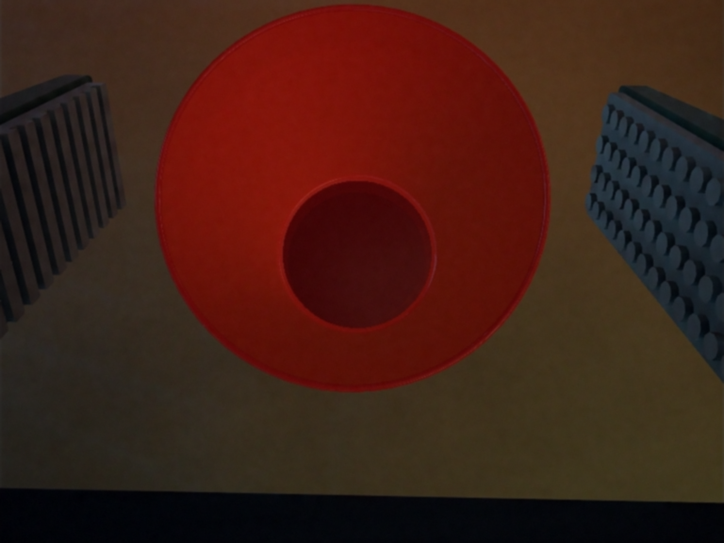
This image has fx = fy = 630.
Prompt: How far away from the viewer does the spot at (291, 400) sit?
Options: 116 millimetres | 230 millimetres | 59 millimetres
Response: 230 millimetres

Prompt: Given the orange red plastic cup at (349, 223) and the spot at (638, 87), return the one farther from the camera.
Options: the spot at (638, 87) | the orange red plastic cup at (349, 223)
Response: the orange red plastic cup at (349, 223)

Prompt: Report the depth difference of the spot at (17, 485) with respect to the spot at (56, 205).
Options: 137 millimetres | 93 millimetres
Response: 137 millimetres

Prompt: What depth does the camera see the spot at (608, 194) at?
Options: 101 millimetres | 12 millimetres | 25 millimetres | 50 millimetres
Response: 101 millimetres

